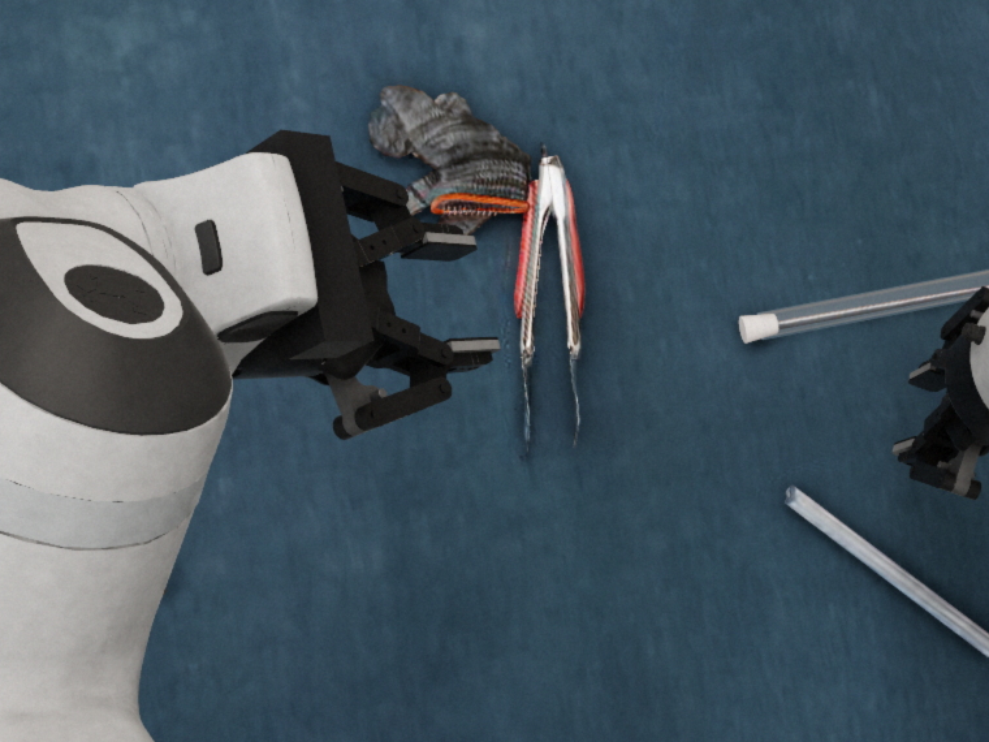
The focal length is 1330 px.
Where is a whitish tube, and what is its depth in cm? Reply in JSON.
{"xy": [905, 579], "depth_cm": 97.0}
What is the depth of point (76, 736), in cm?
43.5
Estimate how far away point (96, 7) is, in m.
1.024
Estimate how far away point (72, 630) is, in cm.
44.2
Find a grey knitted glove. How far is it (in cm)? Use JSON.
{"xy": [458, 154], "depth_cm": 100.0}
